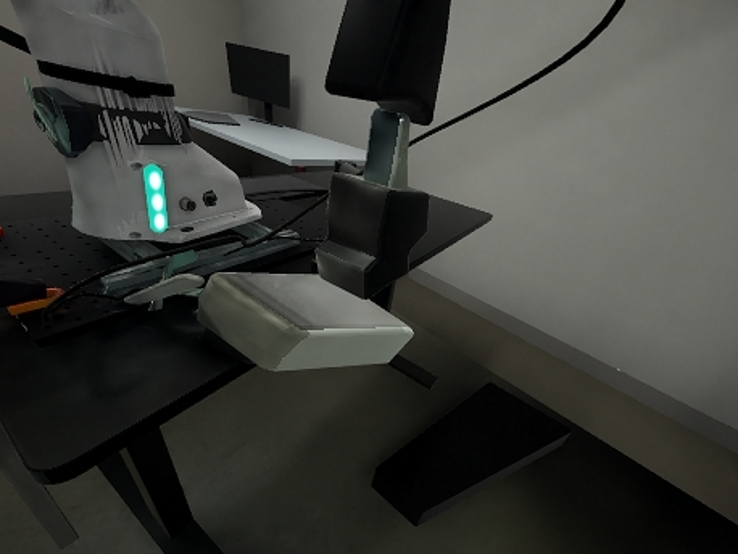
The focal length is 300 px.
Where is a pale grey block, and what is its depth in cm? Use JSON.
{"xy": [228, 306], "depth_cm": 24.9}
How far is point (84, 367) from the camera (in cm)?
26.0
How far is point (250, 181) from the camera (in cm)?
79.1
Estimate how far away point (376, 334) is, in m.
0.249
